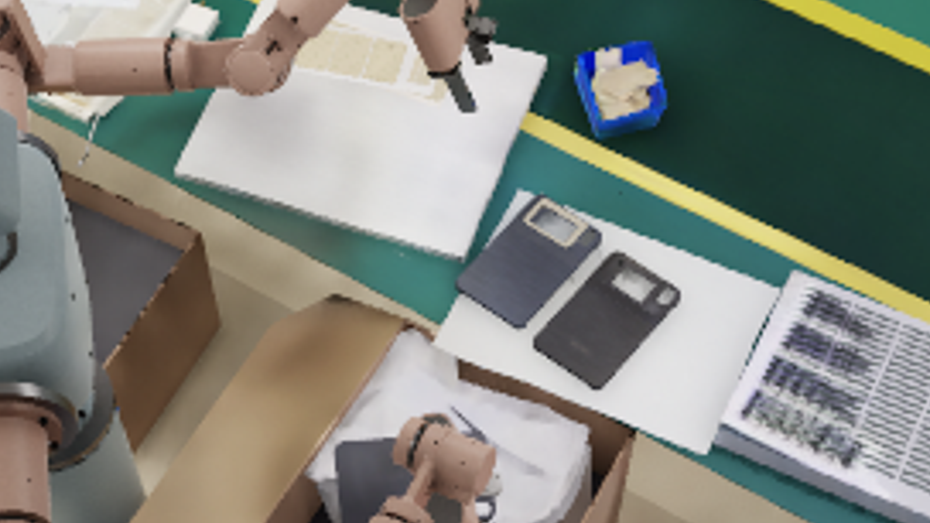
Q: Estimate the distance between the camera and the white sheet at (695, 357). I need it in feet. Roughly is fine. Don't use digits.
A: eight feet
Q: how wide is the navy blue phone case at (507, 264), more than 0.18 feet?
A: yes
